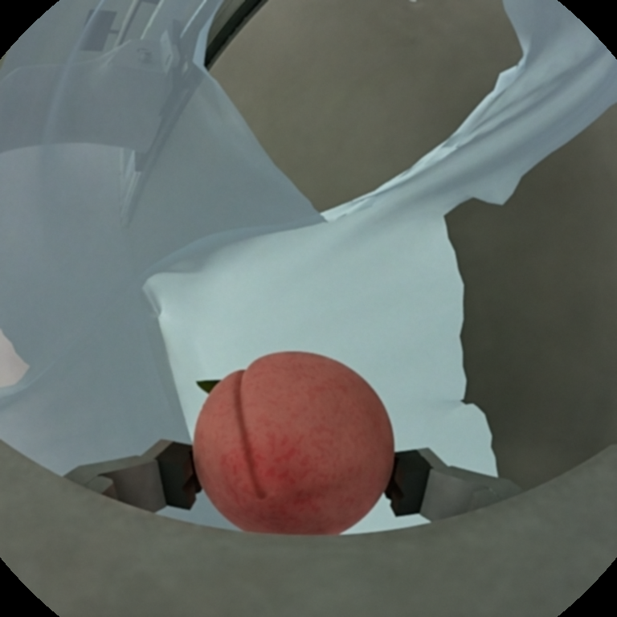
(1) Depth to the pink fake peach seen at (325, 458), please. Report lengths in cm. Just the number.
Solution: 5.7
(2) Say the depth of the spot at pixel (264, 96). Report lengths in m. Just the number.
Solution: 0.144
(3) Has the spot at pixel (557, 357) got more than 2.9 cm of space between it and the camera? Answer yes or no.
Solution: Yes
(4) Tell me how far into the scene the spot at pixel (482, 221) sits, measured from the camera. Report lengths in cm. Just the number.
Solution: 8.4
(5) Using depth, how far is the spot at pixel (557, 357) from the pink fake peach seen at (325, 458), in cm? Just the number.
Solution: 9.2
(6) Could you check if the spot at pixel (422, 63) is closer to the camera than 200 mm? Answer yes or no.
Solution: Yes
